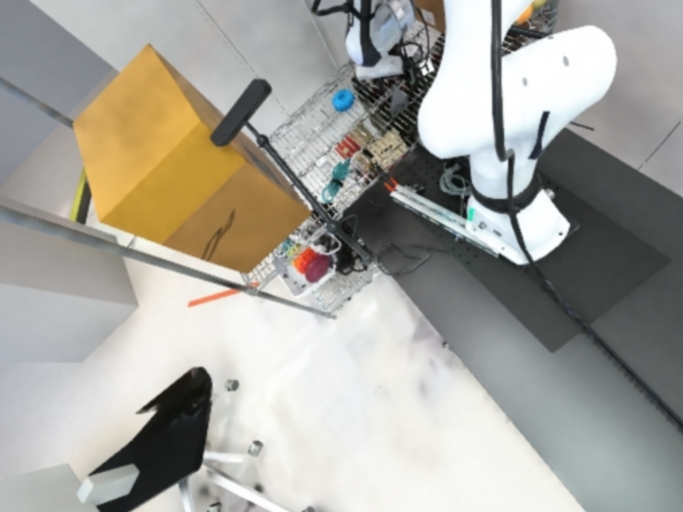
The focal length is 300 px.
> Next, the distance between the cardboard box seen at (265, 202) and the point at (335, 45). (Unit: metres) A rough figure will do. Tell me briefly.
About 1.38 metres.
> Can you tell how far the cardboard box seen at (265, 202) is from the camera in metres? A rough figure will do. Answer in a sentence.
The depth is 0.91 metres.
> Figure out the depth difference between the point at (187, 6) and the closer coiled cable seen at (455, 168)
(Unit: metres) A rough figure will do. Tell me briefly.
Roughly 0.54 metres.
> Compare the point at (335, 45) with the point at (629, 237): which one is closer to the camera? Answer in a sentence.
The point at (629, 237) sits closer.
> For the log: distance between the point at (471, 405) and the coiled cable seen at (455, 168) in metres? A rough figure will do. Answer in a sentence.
I get 1.02 metres.
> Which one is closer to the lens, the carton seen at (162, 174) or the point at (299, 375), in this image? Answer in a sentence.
The nearer one is the carton seen at (162, 174).
